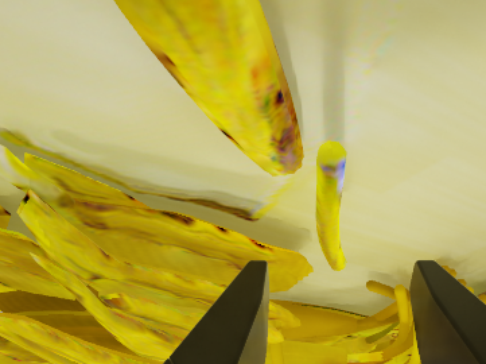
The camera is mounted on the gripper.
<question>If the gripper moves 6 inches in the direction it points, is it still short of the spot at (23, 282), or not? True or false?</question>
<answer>False.</answer>
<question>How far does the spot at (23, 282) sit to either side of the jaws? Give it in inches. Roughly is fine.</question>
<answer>5 inches left.</answer>
